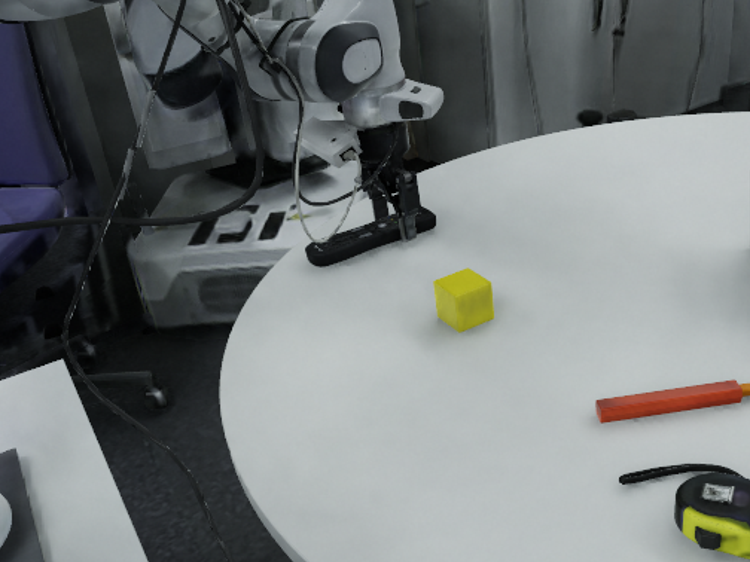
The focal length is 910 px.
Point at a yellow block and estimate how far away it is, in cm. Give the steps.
Location: (463, 302)
Endpoints: (454, 273), (474, 326)
Size in pixels = √((474 − 454)² + (326 − 273)²) = 57 px
Actual size ≈ 6.6 cm
Depth = focal length × actual size / size in pixels = 910 × 6.6 / 57 = 105.4 cm
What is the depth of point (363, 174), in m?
1.304
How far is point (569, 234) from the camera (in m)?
1.220
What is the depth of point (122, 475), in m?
2.078
